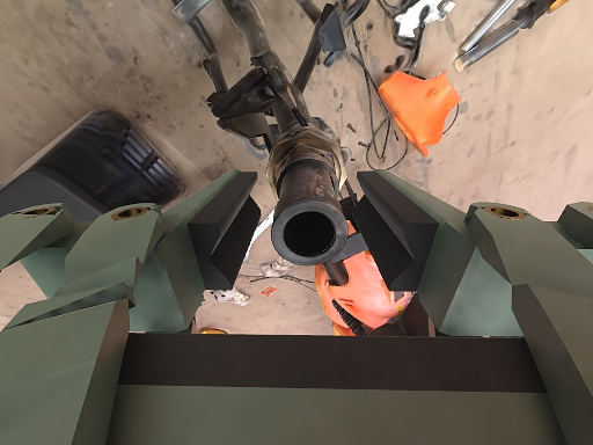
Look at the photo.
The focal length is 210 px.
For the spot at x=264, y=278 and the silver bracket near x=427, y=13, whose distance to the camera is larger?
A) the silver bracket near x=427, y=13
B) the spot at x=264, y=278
B)
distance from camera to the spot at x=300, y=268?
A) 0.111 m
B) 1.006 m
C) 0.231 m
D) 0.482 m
B)
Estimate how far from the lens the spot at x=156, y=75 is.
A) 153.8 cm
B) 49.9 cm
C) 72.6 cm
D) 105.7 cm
B)
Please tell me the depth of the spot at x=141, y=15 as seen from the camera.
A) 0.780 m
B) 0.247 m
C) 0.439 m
C)
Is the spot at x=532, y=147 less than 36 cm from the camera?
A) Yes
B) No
B)
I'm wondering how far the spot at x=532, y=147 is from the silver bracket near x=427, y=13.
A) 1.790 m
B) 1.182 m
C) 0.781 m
C)
